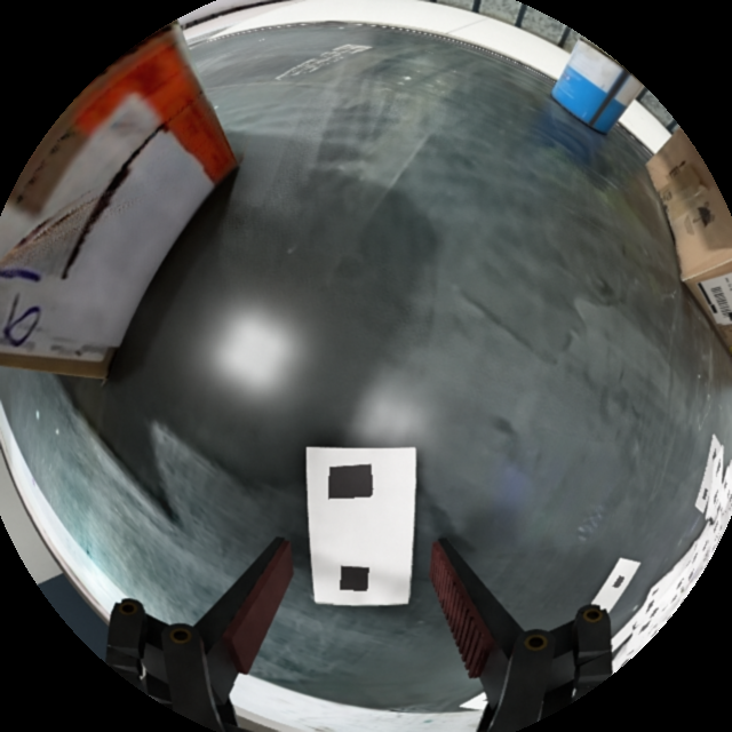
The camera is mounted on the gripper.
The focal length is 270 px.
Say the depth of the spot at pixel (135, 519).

117 millimeters

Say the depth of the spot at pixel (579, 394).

130 millimeters

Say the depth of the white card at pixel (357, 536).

111 millimeters

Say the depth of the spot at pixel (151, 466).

123 millimeters

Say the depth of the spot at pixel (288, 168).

151 millimeters

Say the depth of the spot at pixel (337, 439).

127 millimeters

